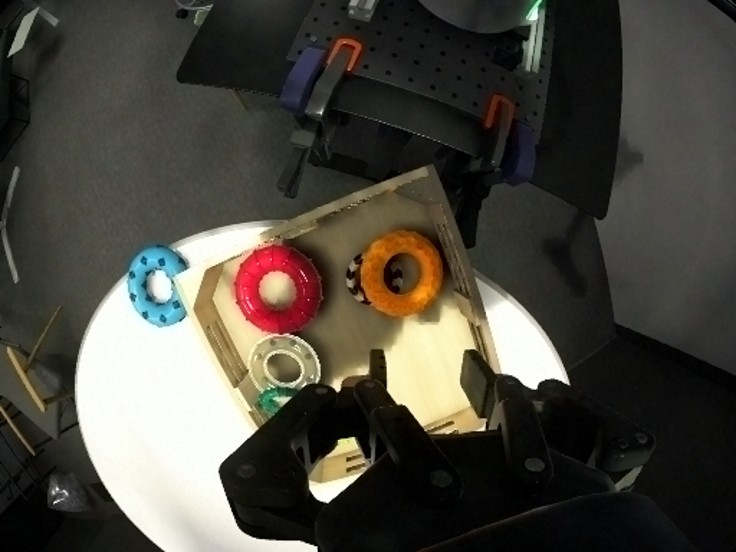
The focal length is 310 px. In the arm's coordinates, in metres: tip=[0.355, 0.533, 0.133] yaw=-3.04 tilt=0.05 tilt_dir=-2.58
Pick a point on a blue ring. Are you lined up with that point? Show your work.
Blue ring: at (154, 311)
Going straight down, the gripper lands at: (391, 301)
Offset right in the image ≈ -0.273 m
Offset up in the image ≈ -0.024 m
Image right, in the arm's axes = (cos(yaw), sin(yaw)) = (cos(-3.04), sin(-3.04)) = (-0.995, -0.101)
Image up, in the arm's axes = (-sin(yaw), cos(yaw)) = (0.101, -0.995)
Move = offset right × image right + offset up × image up = -0.273 × (-0.995, -0.101) + (-0.024) × (0.101, -0.995) = (0.269, 0.051) m
Goal = tip + move = (0.355, 0.533) + (0.269, 0.051) = (0.624, 0.584) m
Distance to move = √(0.269² + 0.051²) = 0.274 m
Lined up (within 0.02 m)? 0.274 ≥ 0.02, so no
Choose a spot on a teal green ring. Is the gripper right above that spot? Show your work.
Teal green ring: at (289, 393)
Going straight down, the gripper lands at: (391, 301)
Offset right in the image ≈ -0.103 m
Offset up in the image ≈ -0.102 m
Image right, in the arm's axes = (cos(yaw), sin(yaw)) = (cos(-3.04), sin(-3.04)) = (-0.995, -0.101)
Image up, in the arm's axes = (-sin(yaw), cos(yaw)) = (0.101, -0.995)
Move = offset right × image right + offset up × image up = -0.103 × (-0.995, -0.101) + (-0.102) × (0.101, -0.995) = (0.092, 0.112) m
Goal = tip + move = (0.355, 0.533) + (0.092, 0.112) = (0.447, 0.645) m
Distance to move = √(0.092² + 0.112²) = 0.145 m
Lined up (within 0.02 m)? 0.145 ≥ 0.02, so no
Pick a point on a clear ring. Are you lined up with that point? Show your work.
Clear ring: at (279, 342)
Going straight down, the gripper lands at: (391, 301)
Offset right in the image ≈ -0.115 m
Offset up in the image ≈ -0.051 m
Image right, in the arm's axes = (cos(yaw), sin(yaw)) = (cos(-3.04), sin(-3.04)) = (-0.995, -0.101)
Image up, in the arm's axes = (-sin(yaw), cos(yaw)) = (0.101, -0.995)
Move = offset right × image right + offset up × image up = -0.115 × (-0.995, -0.101) + (-0.051) × (0.101, -0.995) = (0.109, 0.062) m
Goal = tip + move = (0.355, 0.533) + (0.109, 0.062) = (0.464, 0.595) m
Distance to move = √(0.109² + 0.062²) = 0.125 m
Lined up (within 0.02 m)? 0.125 ≥ 0.02, so no
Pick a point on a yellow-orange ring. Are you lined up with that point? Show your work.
Yellow-orange ring: at (374, 262)
Going straight down, the gripper lands at: (391, 301)
Offset right in the image ≈ -0.018 m
Offset up in the image ≈ 0.039 m
Image right, in the arm's axes = (cos(yaw), sin(yaw)) = (cos(-3.04), sin(-3.04)) = (-0.995, -0.101)
Image up, in the arm's axes = (-sin(yaw), cos(yaw)) = (0.101, -0.995)
Move = offset right × image right + offset up × image up = -0.018 × (-0.995, -0.101) + 0.039 × (0.101, -0.995) = (0.022, -0.037) m
Goal = tip + move = (0.355, 0.533) + (0.022, -0.037) = (0.377, 0.496) m
Distance to move = √(0.022² + (-0.037)²) = 0.043 m
Lined up (within 0.02 m)? 0.043 ≥ 0.02, so no
